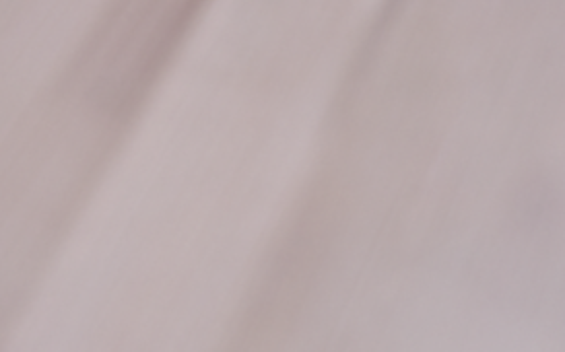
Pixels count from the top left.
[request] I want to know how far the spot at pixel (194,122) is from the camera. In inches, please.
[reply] 9.8
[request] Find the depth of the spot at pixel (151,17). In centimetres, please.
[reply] 26.8
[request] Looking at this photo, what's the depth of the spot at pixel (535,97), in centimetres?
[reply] 24.3
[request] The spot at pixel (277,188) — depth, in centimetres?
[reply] 23.8
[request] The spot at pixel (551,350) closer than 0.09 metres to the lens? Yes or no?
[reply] no
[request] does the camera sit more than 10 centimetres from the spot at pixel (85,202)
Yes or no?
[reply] yes
